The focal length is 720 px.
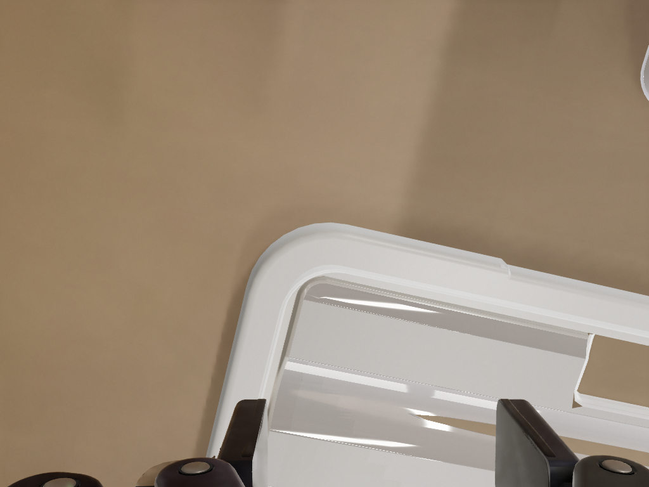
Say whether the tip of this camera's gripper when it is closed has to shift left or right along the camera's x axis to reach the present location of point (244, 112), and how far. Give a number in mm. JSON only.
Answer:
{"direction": "left", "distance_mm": 43}

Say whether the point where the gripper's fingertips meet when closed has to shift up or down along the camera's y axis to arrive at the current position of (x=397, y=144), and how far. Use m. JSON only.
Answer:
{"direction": "up", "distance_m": 0.082}

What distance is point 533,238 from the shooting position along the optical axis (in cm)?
30.7

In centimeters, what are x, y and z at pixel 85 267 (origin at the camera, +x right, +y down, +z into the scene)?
(-9.7, 1.0, 29.3)

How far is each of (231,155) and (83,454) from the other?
0.145 meters

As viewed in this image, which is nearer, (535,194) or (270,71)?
(270,71)

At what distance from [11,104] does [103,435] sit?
142 mm

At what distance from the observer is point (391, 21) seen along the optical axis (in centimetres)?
28.0

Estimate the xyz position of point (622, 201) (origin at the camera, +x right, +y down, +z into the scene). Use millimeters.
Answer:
(126, -18, 307)

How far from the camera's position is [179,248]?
29.5cm

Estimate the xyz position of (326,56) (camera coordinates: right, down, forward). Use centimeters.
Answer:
(0.1, -7.3, 28.1)

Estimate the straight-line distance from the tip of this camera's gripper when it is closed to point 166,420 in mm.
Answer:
181

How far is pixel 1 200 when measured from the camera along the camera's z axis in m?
0.283

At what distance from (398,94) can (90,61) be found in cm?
11.9

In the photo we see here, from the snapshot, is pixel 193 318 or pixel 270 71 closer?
pixel 270 71

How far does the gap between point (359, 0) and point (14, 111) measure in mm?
138

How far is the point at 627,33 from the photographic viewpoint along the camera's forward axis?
0.949ft

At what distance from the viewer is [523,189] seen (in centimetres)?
30.1

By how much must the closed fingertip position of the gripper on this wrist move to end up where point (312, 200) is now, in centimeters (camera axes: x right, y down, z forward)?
(-1.7, -5.9, 14.1)

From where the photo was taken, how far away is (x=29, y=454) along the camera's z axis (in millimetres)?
311

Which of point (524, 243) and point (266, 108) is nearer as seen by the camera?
point (266, 108)

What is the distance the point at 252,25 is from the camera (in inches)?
10.86

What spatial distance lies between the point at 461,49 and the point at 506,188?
60 mm

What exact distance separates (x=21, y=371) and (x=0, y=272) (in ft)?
0.142

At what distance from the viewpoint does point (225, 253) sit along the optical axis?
0.297 metres
